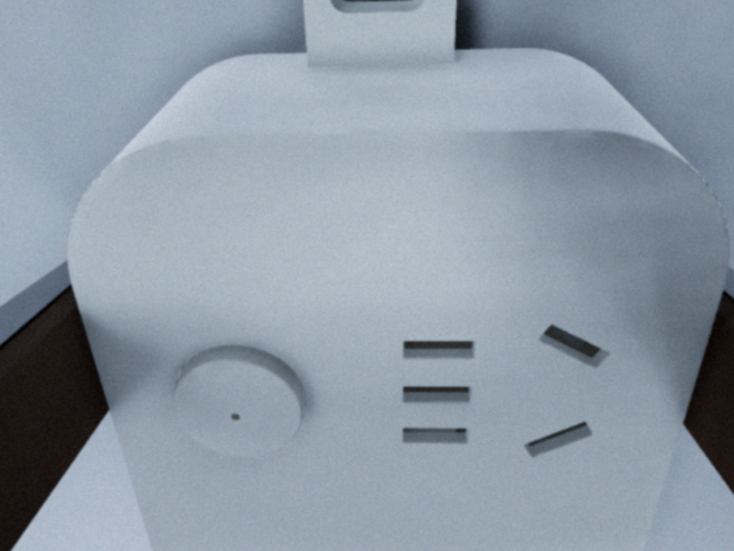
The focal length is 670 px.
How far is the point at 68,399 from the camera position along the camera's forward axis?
0.225 feet

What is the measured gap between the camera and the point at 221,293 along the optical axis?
0.226 ft

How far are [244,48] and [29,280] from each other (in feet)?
0.185

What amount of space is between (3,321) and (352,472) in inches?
1.69

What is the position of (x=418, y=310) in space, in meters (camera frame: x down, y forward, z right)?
(0.004, 0.069, 0.005)

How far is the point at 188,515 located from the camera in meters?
0.088

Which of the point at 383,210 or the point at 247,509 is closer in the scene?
the point at 383,210

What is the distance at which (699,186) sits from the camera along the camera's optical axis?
0.200 ft

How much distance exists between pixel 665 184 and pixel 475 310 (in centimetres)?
2.1

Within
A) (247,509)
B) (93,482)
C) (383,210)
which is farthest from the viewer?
(93,482)

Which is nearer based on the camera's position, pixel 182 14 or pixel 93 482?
pixel 182 14

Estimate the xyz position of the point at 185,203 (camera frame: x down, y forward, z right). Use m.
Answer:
(-0.007, 0.064, -0.017)

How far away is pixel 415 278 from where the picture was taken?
6.7 cm

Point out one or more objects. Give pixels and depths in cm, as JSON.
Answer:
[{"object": "white power strip", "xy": [493, 258], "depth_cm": 6.6}]

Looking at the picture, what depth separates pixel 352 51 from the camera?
79mm

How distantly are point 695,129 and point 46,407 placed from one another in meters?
0.091

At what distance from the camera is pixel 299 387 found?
0.245ft

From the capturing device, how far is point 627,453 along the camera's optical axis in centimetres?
7.9
